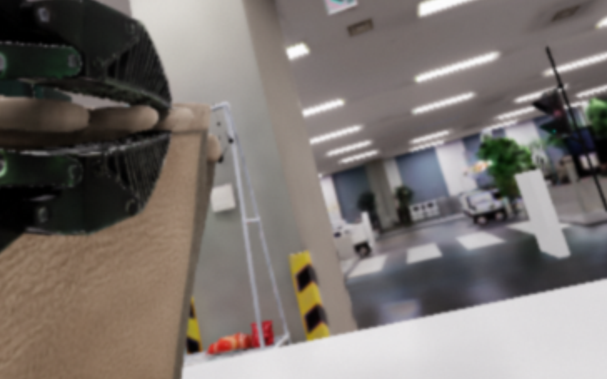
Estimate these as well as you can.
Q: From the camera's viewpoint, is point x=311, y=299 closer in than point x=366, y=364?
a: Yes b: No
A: b: No
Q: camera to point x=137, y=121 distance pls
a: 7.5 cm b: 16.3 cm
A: b: 16.3 cm
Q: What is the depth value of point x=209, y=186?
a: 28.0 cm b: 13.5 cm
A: a: 28.0 cm
